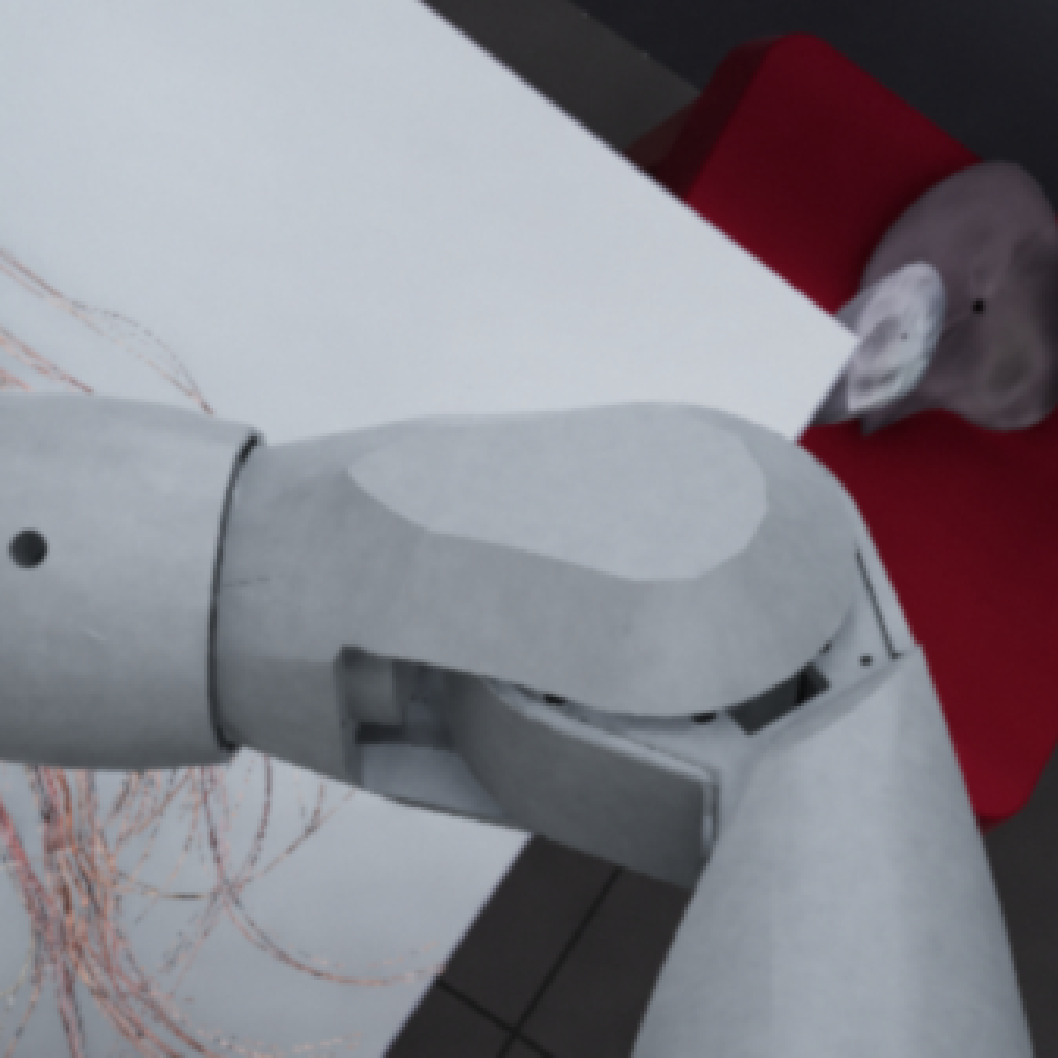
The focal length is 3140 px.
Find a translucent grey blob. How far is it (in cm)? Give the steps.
Position in the image: (977, 287)
Edges: (932, 185), (942, 407)
Apparent size = sqrt((942 - 932)^2 + (407 - 185)^2) = 222 px
Actual size ≈ 10.9 cm
Distance from the camera = focal length * actual size / apparent size = 3140 * 10.9 / 222 = 154.2 cm
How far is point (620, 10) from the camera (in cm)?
196.8
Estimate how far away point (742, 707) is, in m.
0.819
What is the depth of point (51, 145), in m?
1.198
